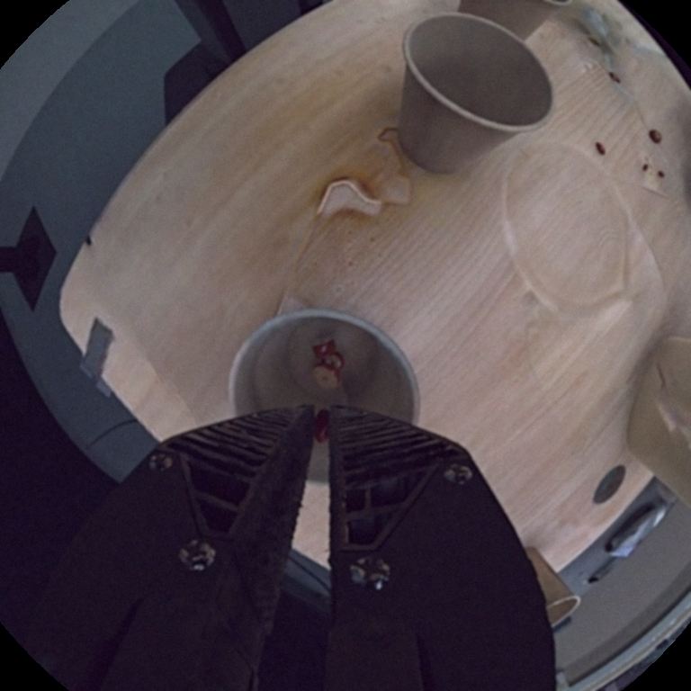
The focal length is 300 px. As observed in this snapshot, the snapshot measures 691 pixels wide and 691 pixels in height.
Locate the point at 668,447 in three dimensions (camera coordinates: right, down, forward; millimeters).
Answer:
(268, 85, 140)

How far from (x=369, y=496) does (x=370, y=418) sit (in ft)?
0.113

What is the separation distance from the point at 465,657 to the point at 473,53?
20.4cm

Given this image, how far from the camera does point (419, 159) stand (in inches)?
6.01

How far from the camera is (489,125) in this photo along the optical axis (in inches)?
3.34

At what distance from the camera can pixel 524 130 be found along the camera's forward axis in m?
0.084

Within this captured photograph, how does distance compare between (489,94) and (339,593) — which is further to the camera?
(489,94)

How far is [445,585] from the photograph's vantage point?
0.025 m

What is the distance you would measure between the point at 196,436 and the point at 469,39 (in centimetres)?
19.7

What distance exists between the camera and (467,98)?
0.133 metres

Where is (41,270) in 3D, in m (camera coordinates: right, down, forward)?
(-1.168, -0.289, 0.730)

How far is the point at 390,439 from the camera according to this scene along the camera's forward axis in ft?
0.202

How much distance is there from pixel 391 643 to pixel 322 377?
0.504 ft

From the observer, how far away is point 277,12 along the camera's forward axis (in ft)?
0.739

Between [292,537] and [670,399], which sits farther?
[670,399]

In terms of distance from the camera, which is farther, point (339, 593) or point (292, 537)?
point (292, 537)

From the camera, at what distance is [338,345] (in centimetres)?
18.1

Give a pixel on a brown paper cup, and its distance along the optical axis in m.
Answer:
(453,116), 0.092 m
